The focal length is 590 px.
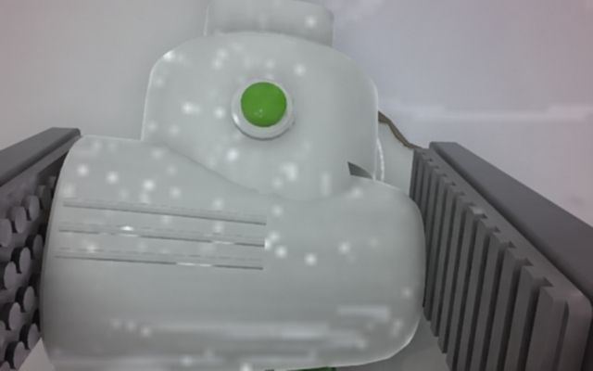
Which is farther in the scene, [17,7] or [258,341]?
[17,7]

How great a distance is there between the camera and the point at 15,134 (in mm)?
152

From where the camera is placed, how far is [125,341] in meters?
0.077

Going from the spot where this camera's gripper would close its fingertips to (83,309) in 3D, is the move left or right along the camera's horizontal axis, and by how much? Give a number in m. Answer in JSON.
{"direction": "left", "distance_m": 0.020}

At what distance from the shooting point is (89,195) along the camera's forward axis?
7.6 centimetres

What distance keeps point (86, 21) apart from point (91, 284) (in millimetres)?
103

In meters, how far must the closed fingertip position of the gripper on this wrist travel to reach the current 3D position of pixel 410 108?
0.062

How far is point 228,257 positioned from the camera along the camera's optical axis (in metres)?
0.077

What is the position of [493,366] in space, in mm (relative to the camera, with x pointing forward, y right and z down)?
(61, 20, 19)

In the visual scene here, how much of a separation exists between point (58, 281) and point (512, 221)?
0.179ft

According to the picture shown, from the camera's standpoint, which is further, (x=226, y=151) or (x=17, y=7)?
(x=17, y=7)

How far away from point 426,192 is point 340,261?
1.9 cm

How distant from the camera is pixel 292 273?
0.079 meters

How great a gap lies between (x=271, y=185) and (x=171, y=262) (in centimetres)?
1.7

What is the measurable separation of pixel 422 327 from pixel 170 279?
0.086 m

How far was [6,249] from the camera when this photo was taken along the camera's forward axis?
0.067 m

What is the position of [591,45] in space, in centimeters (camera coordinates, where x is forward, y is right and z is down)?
(14.8, 7.5, -3.5)

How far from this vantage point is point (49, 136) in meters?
0.090

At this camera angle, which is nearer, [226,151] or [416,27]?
[226,151]

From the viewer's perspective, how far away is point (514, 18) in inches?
5.90

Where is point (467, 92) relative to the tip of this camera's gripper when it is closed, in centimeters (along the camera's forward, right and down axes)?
(4.6, 5.0, -2.6)

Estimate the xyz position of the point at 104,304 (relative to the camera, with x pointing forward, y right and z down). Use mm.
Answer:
(74, -24, 15)

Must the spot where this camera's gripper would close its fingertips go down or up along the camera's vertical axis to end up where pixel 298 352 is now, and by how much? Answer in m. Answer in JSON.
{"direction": "down", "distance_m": 0.021}

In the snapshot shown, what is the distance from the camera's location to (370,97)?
98 millimetres

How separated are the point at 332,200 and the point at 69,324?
0.126 ft
